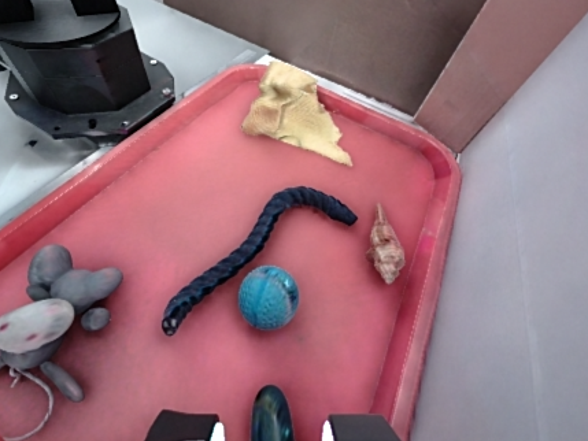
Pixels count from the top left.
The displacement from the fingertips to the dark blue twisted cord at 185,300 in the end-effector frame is six centimetres to the left, five centimetres up and five centimetres forward.
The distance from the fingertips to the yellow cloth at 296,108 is twenty-eight centimetres.
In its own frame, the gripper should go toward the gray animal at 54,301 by thirteen centimetres to the left and five centimetres up.
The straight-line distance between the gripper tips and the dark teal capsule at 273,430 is two centimetres.
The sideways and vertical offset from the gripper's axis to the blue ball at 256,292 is one centimetre to the left and five centimetres up.
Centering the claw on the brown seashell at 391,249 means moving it nine centimetres to the right and eight centimetres up.
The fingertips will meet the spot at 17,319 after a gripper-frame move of fourteen centimetres to the left, five centimetres up and one centimetre forward.
